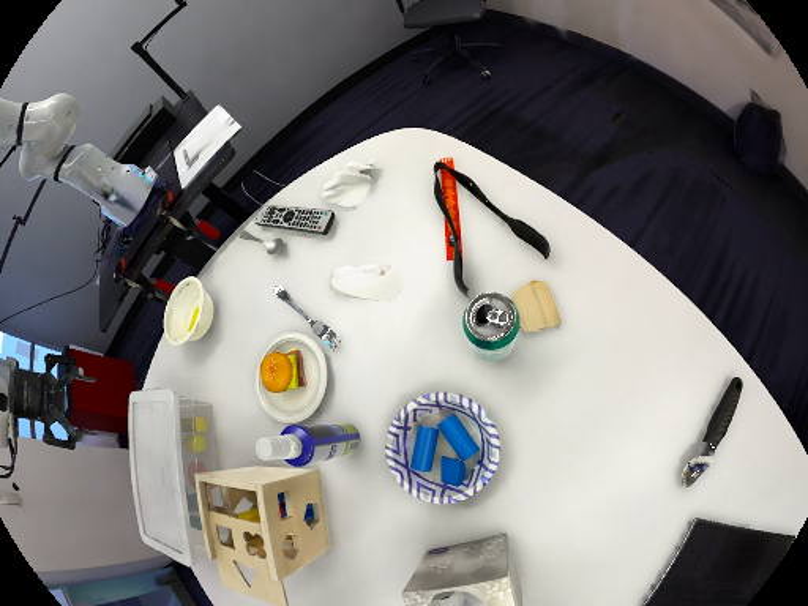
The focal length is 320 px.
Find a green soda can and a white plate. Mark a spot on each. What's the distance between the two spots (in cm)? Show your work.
Green soda can: pixel (499, 335), depth ≈ 31.6 cm
White plate: pixel (316, 373), depth ≈ 49.0 cm
Gap across the image ≈ 25.5 cm
Depth gap = 49.0 − 31.6 = 17.4 cm
Total distance = √(gap across the image² + depth gap²) = √(25.5² + 17.4²) = 30.9 cm
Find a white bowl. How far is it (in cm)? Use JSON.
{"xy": [179, 306], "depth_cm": 61.1}
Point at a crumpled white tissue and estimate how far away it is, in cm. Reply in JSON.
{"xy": [336, 187], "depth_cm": 59.8}
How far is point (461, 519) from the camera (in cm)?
36.1
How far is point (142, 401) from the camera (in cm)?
44.8
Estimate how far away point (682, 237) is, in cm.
102.2
